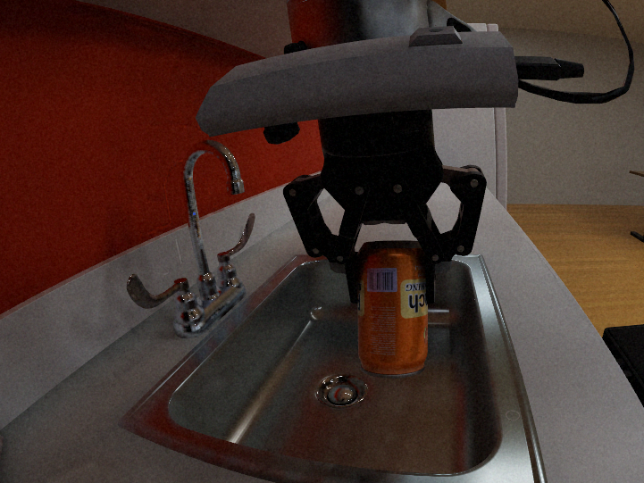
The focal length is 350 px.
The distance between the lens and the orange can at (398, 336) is 24 cm.
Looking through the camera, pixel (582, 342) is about 29 cm away.
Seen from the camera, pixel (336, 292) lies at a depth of 66 cm.
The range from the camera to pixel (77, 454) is 22 cm.
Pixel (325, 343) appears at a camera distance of 58 cm.
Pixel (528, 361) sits 29 cm from the camera.
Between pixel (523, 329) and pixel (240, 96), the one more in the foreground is pixel (240, 96).
